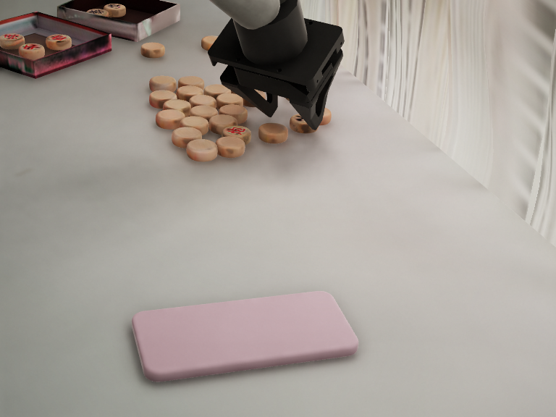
the spot at [55, 287] depth (from camera): 62 cm
distance from camera to the pink slab near [216, 334]: 58 cm
spatial distance the spot at [286, 177] to the pink slab near [216, 334]: 24 cm
true distance the spot at [18, 258] to the spot at [197, 108]: 28 cm
